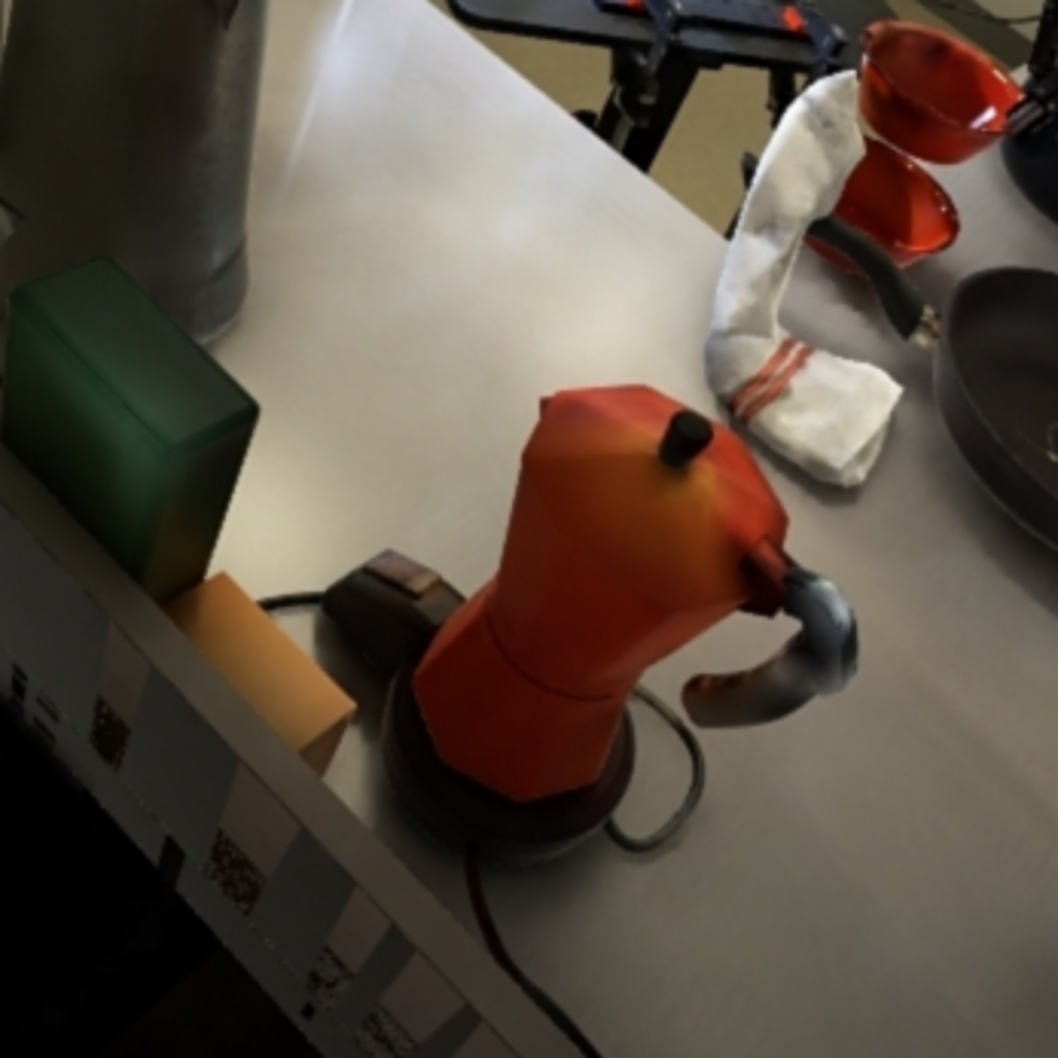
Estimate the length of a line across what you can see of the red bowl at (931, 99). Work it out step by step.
True size ≈ 13.1 cm
Edges: (863, 62), (1008, 135)
Size in pixels = √((1008 - 863)² + (135 - 62)²) = 162 px
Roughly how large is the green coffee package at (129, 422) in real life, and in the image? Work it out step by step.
True size ≈ 12.3 cm
Edges: (8, 295), (222, 520)
Size in pixels = √((222 - 8)² + (520 - 295)²) = 311 px
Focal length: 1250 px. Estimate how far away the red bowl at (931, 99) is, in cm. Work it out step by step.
Depth = focal length × true size / size in pixels = 1250 × 13.1 / 162 = 101.1 cm
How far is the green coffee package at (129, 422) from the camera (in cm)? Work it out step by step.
Depth = focal length × true size / size in pixels = 1250 × 12.3 / 311 = 49.4 cm
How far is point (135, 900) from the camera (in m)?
0.941
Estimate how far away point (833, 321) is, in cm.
99.4
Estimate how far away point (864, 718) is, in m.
0.738
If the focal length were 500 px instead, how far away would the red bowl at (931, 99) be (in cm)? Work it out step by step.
Depth = focal length × true size / size in pixels = 500 × 13.1 / 162 = 40.4 cm
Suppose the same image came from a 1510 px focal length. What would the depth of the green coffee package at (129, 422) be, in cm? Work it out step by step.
Depth = focal length × true size / size in pixels = 1510 × 12.3 / 311 = 59.7 cm
